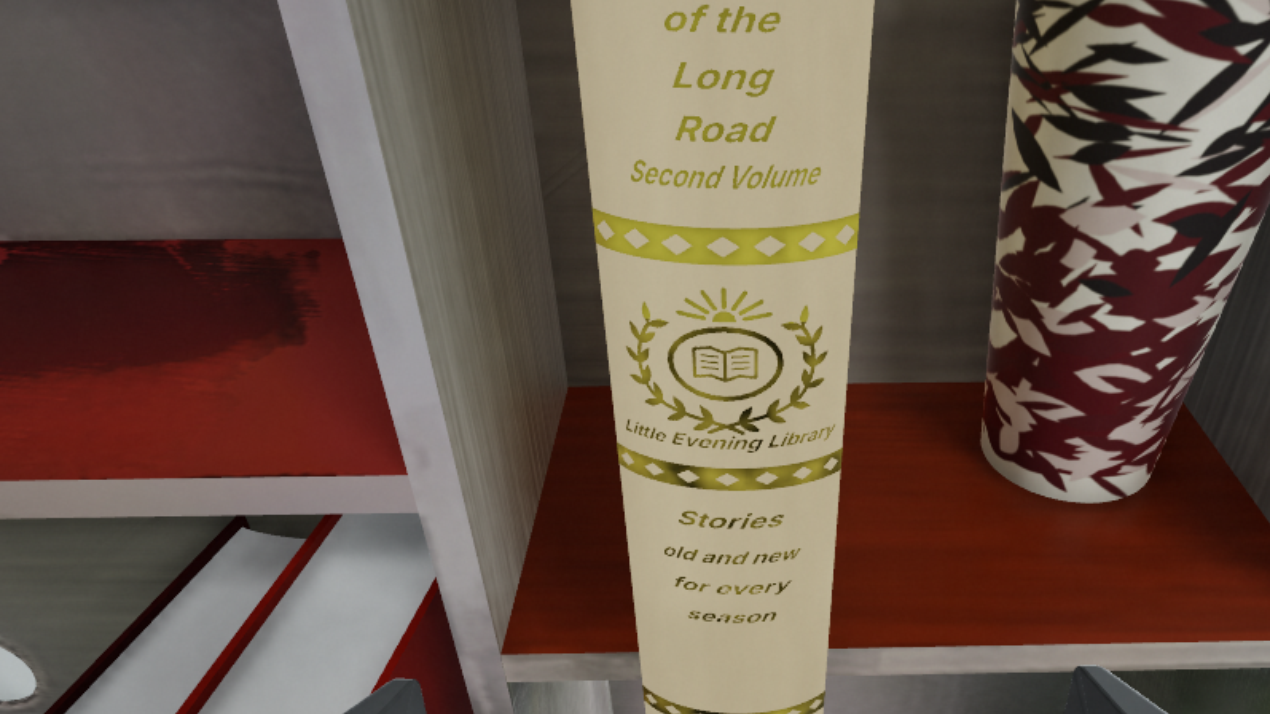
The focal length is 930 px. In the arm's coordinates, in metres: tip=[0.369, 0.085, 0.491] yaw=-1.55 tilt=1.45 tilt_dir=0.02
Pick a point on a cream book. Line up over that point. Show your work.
Cream book: pixel (741, 112)
Going straight down, the gripper lands: below the image
Gap right in the image ≈ -0.001 m
Gap up in the image ≈ 0.073 m
Image right, in the arm's axes = (cos(yaw), sin(yaw)) = (cos(-1.55), sin(-1.55)) = (0.021, -1.000)
Image up, in the arm's axes = (-sin(yaw), cos(yaw)) = (1.000, 0.021)
Move = gap right × image right + gap up × image up = -0.001 × (0.021, -1.000) + 0.073 × (1.000, 0.021) = (0.073, 0.003) m
New position = tip + move = (0.369, 0.085) + (0.073, 0.003) = (0.442, 0.088) m
Length of the move = √(0.073² + 0.003²) = 0.073 m
Lined up to begin with (within 0.02 m)? 0.073 ≥ 0.02, so no
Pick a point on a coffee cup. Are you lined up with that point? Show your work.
Coffee cup: pixel (1191, 90)
Going straight down, the gripper lands: below the image
Gap right in the image ≈ 0.104 m
Gap up in the image ≈ 0.160 m
Image right, in the arm's axes = (cos(yaw), sin(yaw)) = (cos(-1.55), sin(-1.55)) = (0.021, -1.000)
Image up, in the arm's axes = (-sin(yaw), cos(yaw)) = (1.000, 0.021)
Move = gap right × image right + gap up × image up = 0.104 × (0.021, -1.000) + 0.160 × (1.000, 0.021) = (0.162, -0.101) m
New position = tip + move = (0.369, 0.085) + (0.162, -0.101) = (0.531, -0.016) m
Length of the move = √(0.162² + (-0.101)²) = 0.191 m
Lined up (within 0.02 m)? 0.191 ≥ 0.02, so no
